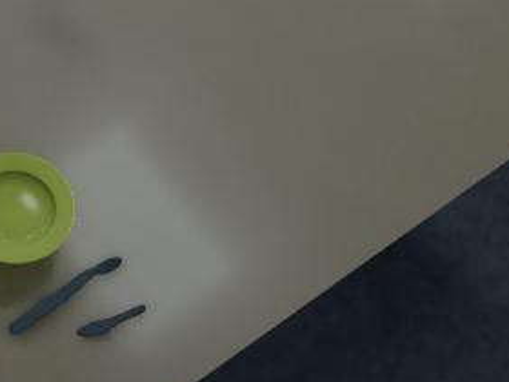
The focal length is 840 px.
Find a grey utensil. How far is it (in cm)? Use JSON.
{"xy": [113, 264], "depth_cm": 96.0}
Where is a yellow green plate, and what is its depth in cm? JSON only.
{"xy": [4, 193], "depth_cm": 90.9}
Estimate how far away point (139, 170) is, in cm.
101.8
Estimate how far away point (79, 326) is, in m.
0.934
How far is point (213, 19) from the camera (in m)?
1.122
